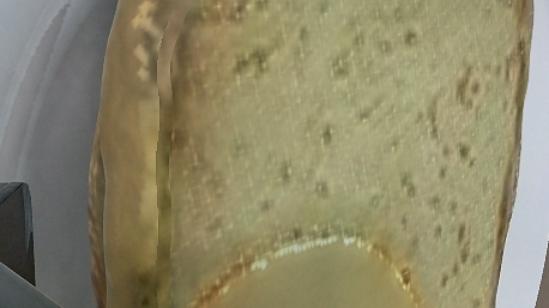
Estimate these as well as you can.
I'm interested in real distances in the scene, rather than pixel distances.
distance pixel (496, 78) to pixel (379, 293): 54 millimetres
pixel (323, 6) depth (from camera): 168 millimetres
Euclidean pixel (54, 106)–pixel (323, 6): 54 millimetres
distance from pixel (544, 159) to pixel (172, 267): 178 millimetres
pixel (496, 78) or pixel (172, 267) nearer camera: Pixel (172, 267)
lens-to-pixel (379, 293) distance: 193 millimetres
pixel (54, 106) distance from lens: 188 millimetres
